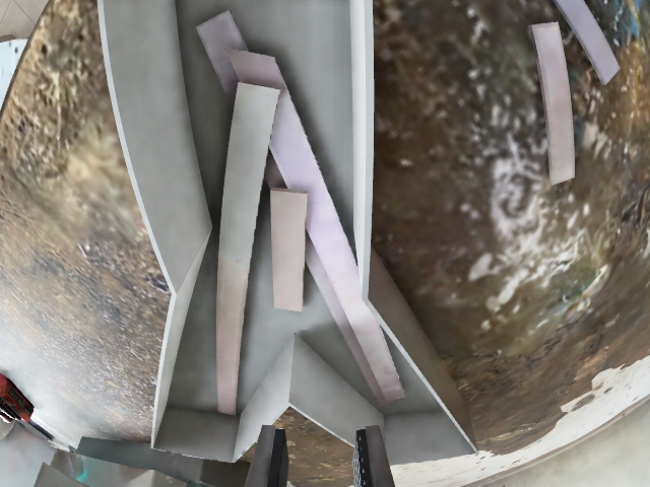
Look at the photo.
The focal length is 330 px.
Input: Can you tell if the offcut at (282, 206) is closer to the camera than the long white strip at (219, 28)? Yes or no?
Output: No.
Input: Can you tell if the short strip at (551, 82) is closer to the camera than pixel (83, 329)? Yes or no?
Output: Yes.
Input: Can you tell if pixel (518, 54) is closer to the camera than pixel (560, 406)? Yes or no?
Output: Yes.
